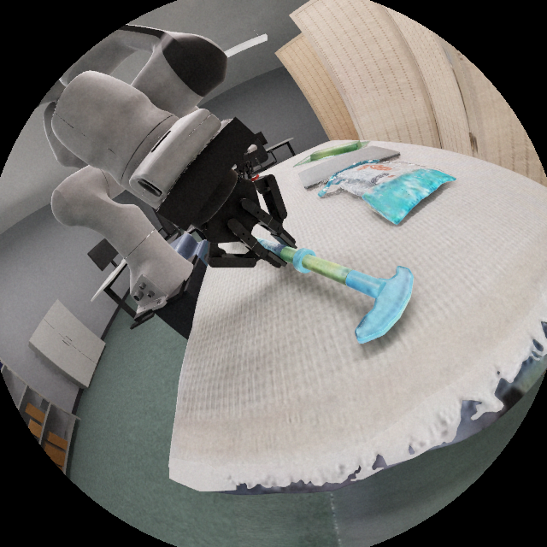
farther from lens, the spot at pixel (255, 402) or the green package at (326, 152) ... the green package at (326, 152)
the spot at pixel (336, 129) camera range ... 139 centimeters
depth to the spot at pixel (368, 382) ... 13 centimeters
